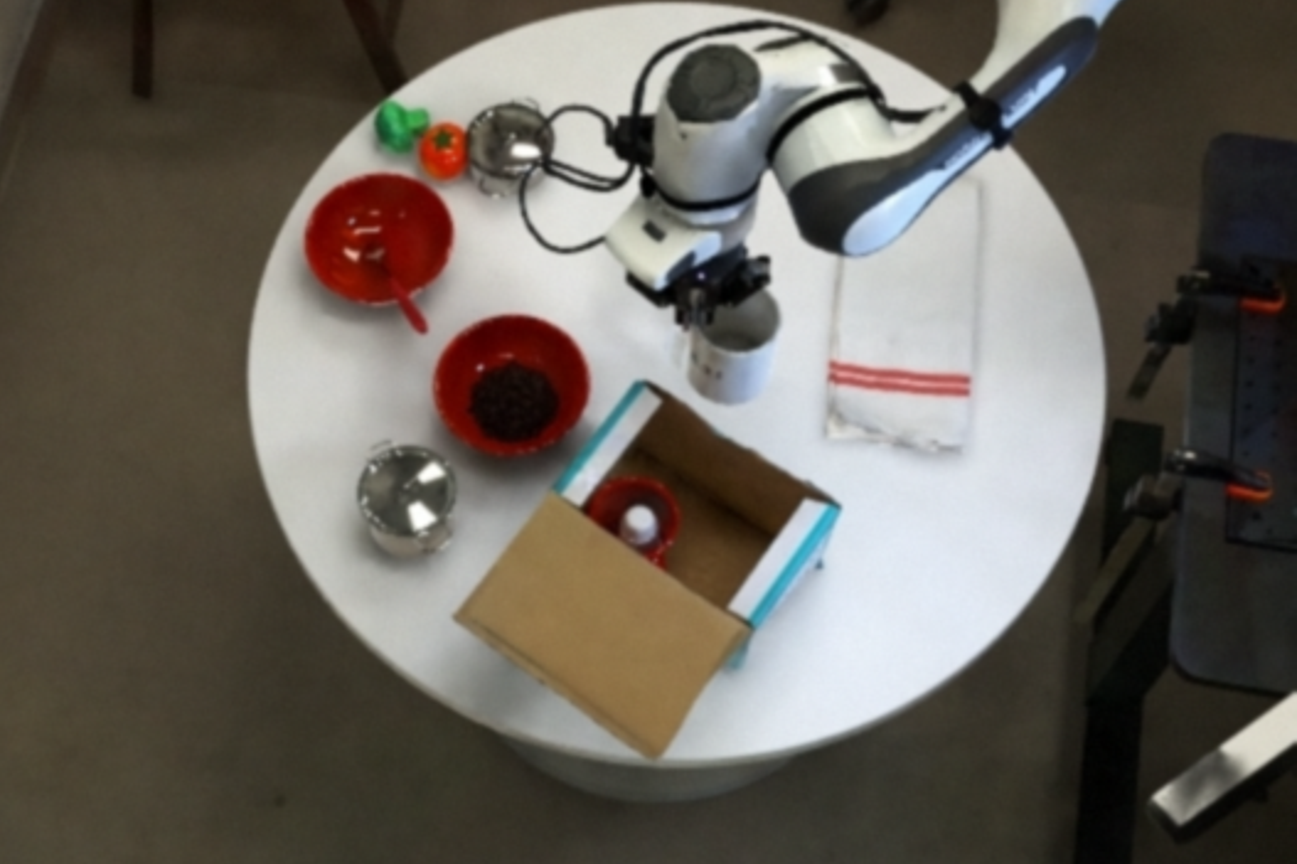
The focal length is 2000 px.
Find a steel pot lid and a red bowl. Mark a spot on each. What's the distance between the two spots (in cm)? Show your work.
Steel pot lid: at (424, 481), depth ≈ 200.4 cm
Red bowl: at (422, 242), depth ≈ 219.1 cm
Difference across the image ≈ 26.2 cm
Depth difference = 219.1 - 200.4 = 18.7 cm
Distance = √(difference across the image² + depth difference²) = √(26.2² + 18.7²) = 32.2 cm
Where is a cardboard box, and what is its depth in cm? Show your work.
Position in the image: (631, 683)
Edge pixels: (551, 487), (750, 641)
Apparent size = √((750 - 551)² + (641 - 487)²) = 252 px
True size ≈ 23.8 cm
Distance = focal length · true size / apparent size = 2000 · 23.8 / 252 = 188.9 cm
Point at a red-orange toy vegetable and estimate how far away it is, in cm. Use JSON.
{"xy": [436, 148], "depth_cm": 220.1}
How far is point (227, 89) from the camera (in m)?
3.195
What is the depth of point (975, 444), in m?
2.071
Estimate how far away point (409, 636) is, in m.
2.012
